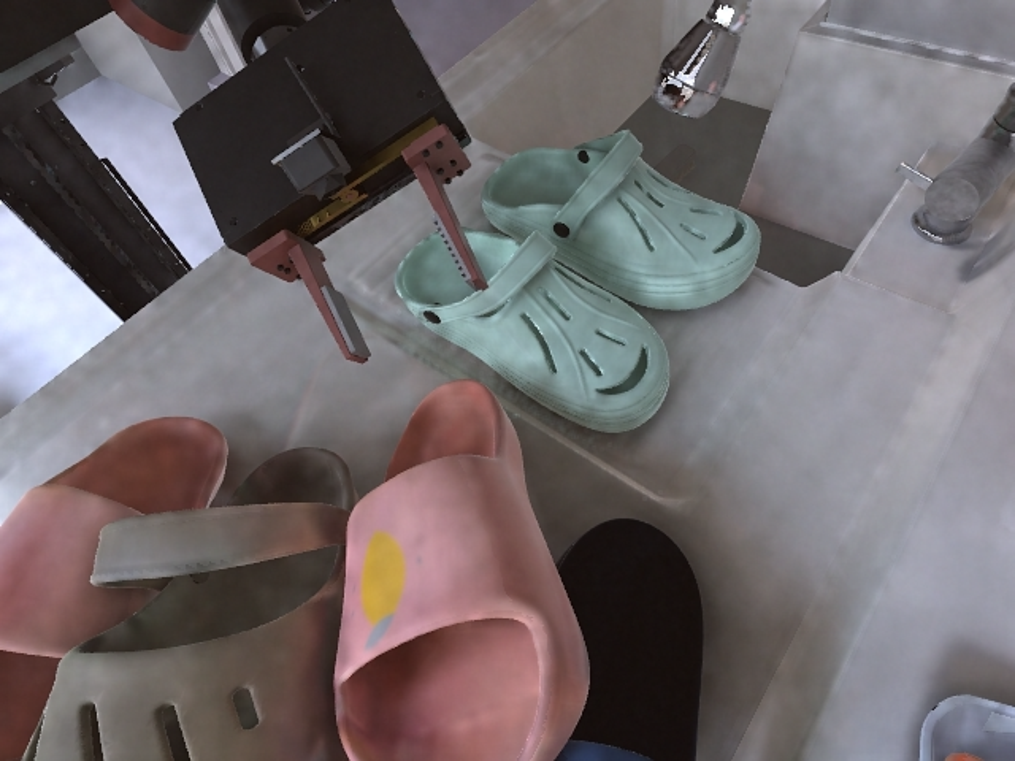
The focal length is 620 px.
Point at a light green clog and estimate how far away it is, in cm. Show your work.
Position in the image: (559, 367)
Edges: (502, 375), (572, 272)
Apparent size = sqrt((572 - 502)^2 + (375 - 272)^2) = 125 px
Real size: about 9.0 cm
Depth = focal length * real size / apparent size = 620 * 9.0 / 125 = 44.6 cm
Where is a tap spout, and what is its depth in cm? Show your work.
Position in the image: (697, 67)
Edges: (677, 43), (734, 65)
Apparent size = sqrt((734 - 677)^2 + (65 - 43)^2) = 61 px
Real size: about 3.4 cm
Depth = focal length * real size / apparent size = 620 * 3.4 / 61 = 34.6 cm
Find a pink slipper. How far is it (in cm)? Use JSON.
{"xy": [462, 579], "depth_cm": 23.4}
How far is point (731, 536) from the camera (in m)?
0.37
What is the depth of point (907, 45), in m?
0.54
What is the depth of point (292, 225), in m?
0.34
